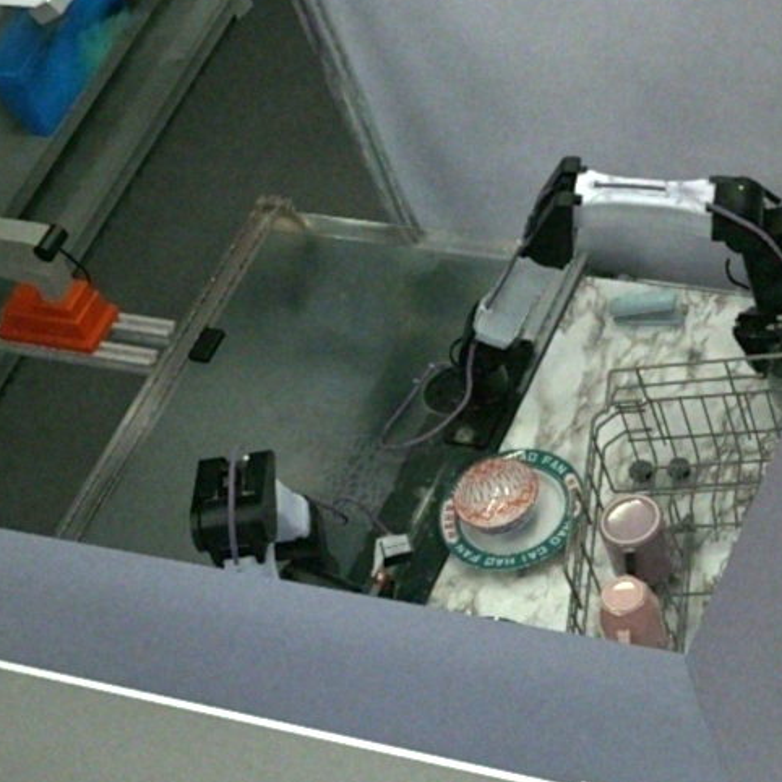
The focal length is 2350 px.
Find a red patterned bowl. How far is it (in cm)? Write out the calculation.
Pixel: (492, 485)
Edge pixels: (452, 496), (536, 496)
Apparent span = 536 - 452 = 84 px
Real span ≈ 11.4 cm
Distance from the camera = focal length * real span / apparent span = 2350 * 11.4 / 84 = 318.9 cm
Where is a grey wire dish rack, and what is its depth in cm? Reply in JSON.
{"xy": [687, 524], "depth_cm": 307.7}
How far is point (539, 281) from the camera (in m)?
3.15
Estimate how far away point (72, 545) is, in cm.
210.5
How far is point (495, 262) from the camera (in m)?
3.56
